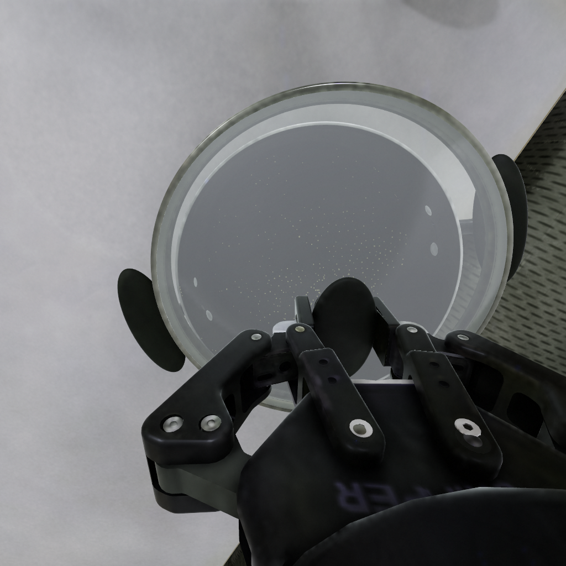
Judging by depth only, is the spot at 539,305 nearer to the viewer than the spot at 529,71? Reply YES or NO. NO
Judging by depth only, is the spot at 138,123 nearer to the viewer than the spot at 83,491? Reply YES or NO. YES
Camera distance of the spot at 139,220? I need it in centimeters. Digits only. 32
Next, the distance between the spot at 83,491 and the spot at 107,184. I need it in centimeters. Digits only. 48
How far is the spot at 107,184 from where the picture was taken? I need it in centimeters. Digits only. 31
